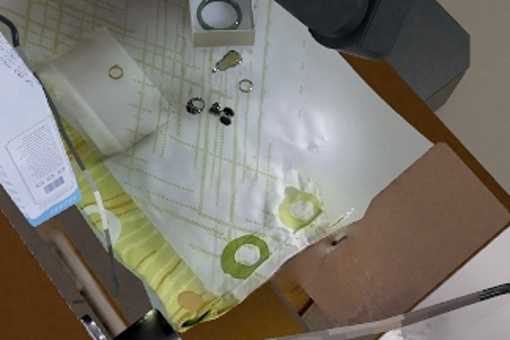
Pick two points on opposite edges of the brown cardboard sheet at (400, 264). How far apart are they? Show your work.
Actual span ≈ 14.2 cm
Edge pixels: (362, 217), (424, 294)
Span in pixels = √((424 − 362)² + (294 − 217)²) = 99 px
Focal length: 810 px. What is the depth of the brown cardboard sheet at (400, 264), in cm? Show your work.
Distance from the camera = focal length × actual span ÷ span in pixels = 810 × 14.2 ÷ 99 = 116.2 cm
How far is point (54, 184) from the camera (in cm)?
95.5
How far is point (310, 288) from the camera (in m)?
1.137
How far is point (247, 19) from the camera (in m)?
1.316
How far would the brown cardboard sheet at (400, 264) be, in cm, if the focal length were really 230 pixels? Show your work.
Distance from the camera = focal length × actual span ÷ span in pixels = 230 × 14.2 ÷ 99 = 33.0 cm
